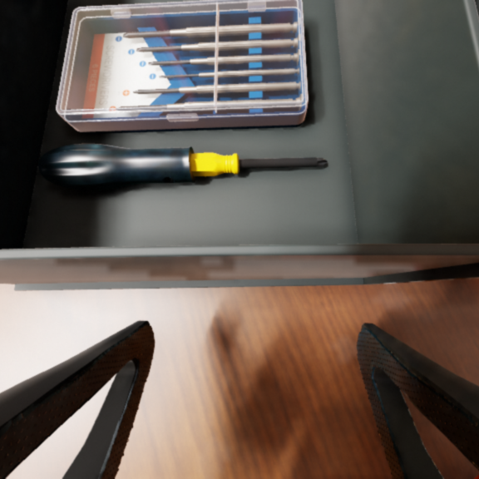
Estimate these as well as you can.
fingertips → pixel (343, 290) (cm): 5.5
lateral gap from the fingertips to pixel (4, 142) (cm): left by 12.5
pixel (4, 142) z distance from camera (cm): 12.2
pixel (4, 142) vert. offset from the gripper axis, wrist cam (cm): up by 6.6
